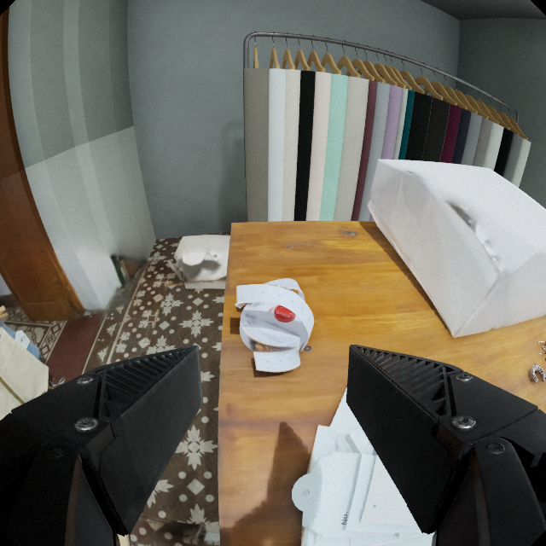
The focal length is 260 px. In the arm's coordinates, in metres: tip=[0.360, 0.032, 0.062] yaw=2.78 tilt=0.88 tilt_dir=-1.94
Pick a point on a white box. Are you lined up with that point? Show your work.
White box: pixel (469, 233)
Going straight down, the gripper lands at: (271, 437)
Gap right in the image ≈ 0.212 m
Gap up in the image ≈ 0.144 m
Image right, in the arm's axes = (cos(yaw), sin(yaw)) = (cos(2.78), sin(2.78)) = (-0.935, 0.354)
Image up, in the arm's axes = (-sin(yaw), cos(yaw)) = (-0.354, -0.935)
Move = gap right · image right + gap up · image up = 0.212 · (-0.935, 0.354) + 0.144 · (-0.354, -0.935) = (-0.249, -0.060) m
Target = tip + move = (0.360, 0.032) + (-0.249, -0.060) = (0.111, -0.028) m
Distance to move = √((-0.249)² + (-0.060)²) = 0.256 m
Lined up (within 0.02 m)? 0.256 ≥ 0.02, so no
